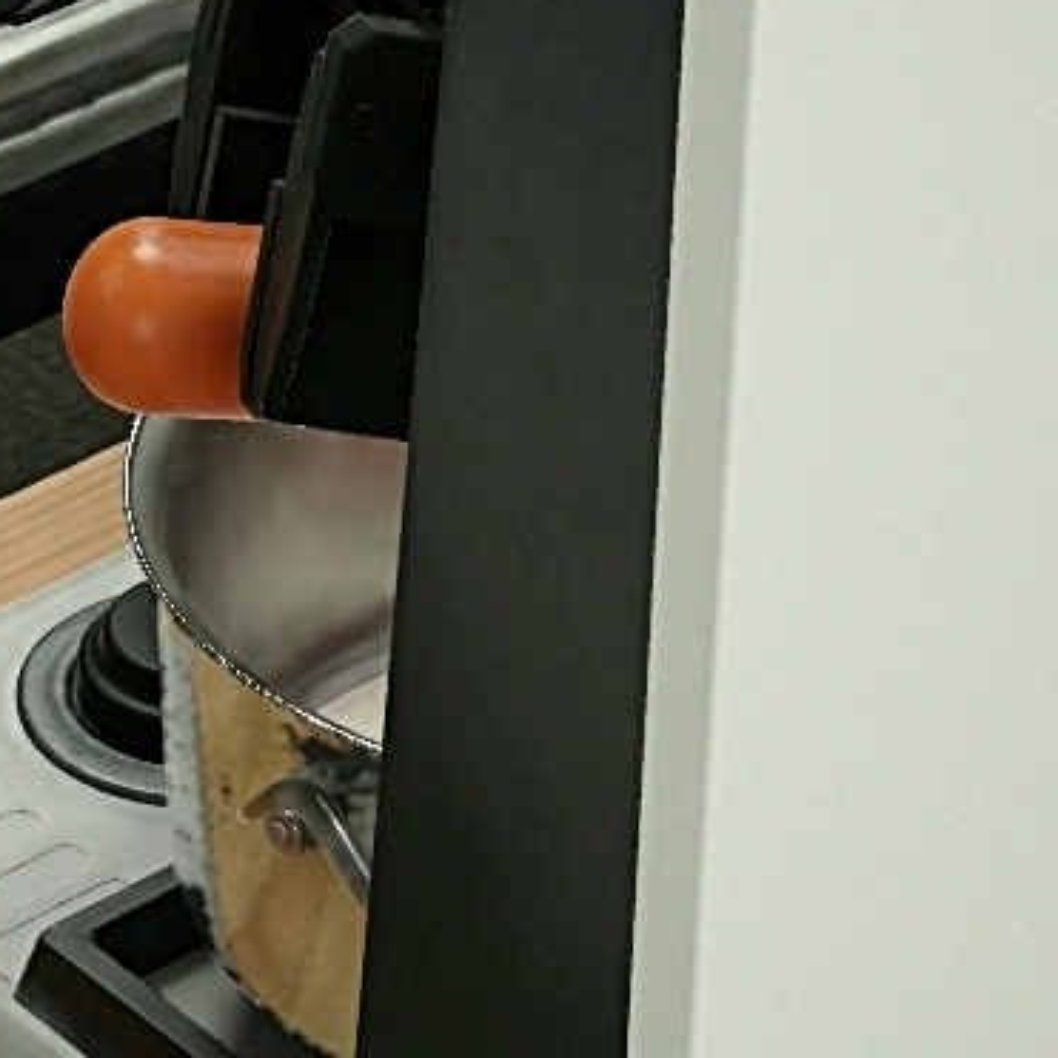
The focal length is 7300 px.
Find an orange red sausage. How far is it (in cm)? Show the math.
Position in the image: (163, 320)
Opposite edges: (155, 415), (165, 217)
Apparent size = sqrt((165 - 155)^2 + (415 - 217)^2) = 198 px
Real size: about 2.4 cm
Distance = focal length * real size / apparent size = 7300 * 2.4 / 198 = 88.5 cm
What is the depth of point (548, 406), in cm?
76.1
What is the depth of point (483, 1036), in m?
0.81
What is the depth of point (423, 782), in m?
0.80
